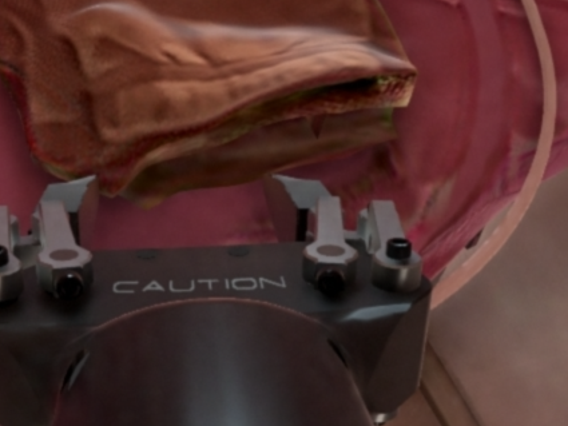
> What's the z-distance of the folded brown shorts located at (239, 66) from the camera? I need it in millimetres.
242
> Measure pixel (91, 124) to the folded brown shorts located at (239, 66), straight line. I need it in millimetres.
60
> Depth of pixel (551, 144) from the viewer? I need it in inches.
10.7
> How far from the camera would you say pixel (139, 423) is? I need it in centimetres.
6.8
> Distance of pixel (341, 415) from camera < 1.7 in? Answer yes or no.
No
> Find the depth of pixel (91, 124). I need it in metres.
0.228
